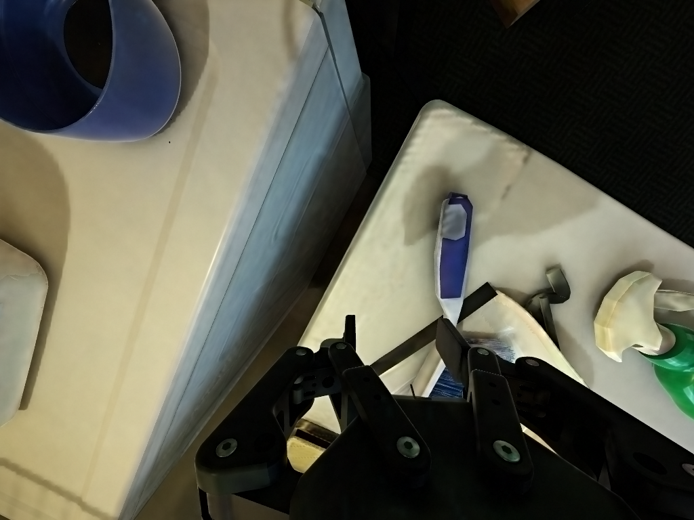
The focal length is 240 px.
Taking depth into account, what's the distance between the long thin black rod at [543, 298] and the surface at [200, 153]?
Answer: Approximately 337 mm.
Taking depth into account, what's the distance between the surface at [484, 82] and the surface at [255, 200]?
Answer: Approximately 1222 mm.
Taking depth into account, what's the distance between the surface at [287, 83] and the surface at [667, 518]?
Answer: Approximately 238 mm.
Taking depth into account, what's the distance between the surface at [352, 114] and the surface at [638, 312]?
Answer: Approximately 384 mm.
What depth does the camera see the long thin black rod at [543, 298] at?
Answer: That's 250 mm.
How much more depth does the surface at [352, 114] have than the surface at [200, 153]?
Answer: Estimated 168 mm.
